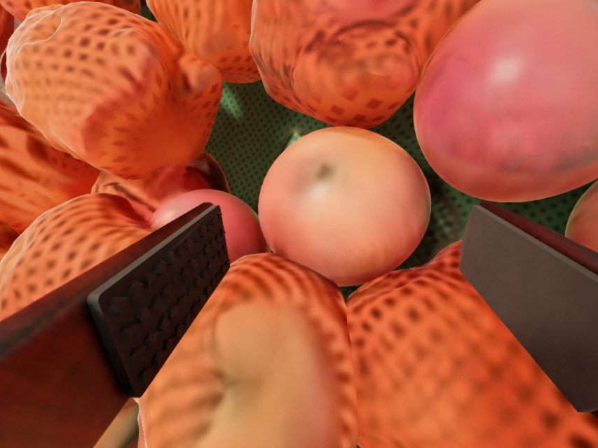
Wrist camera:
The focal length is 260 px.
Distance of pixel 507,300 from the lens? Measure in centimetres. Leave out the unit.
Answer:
6.2
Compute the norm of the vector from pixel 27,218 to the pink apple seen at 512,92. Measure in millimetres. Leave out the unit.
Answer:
239
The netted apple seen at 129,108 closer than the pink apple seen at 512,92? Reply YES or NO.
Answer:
NO.
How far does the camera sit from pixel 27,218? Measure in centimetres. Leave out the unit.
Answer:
16.4
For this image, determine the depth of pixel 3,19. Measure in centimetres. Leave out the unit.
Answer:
21.2
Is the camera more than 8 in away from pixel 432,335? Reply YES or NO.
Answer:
NO.
